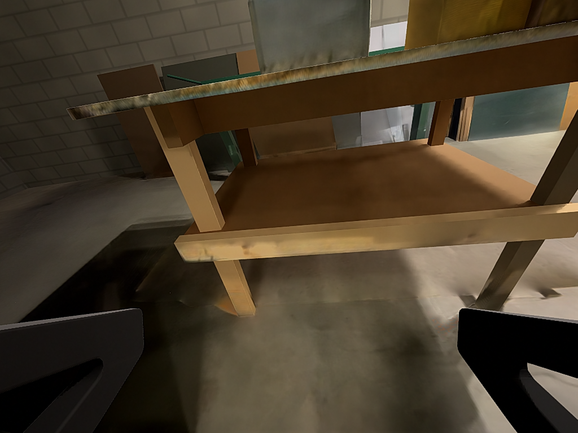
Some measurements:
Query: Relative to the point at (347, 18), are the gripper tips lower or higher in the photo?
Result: Lower
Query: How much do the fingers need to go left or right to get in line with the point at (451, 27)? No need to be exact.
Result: Right by 21 cm
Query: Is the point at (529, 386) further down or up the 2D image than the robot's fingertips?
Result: Down
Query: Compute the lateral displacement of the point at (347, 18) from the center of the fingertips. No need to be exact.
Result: Right by 8 cm
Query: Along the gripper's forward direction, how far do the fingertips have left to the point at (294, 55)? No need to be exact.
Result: ~29 cm
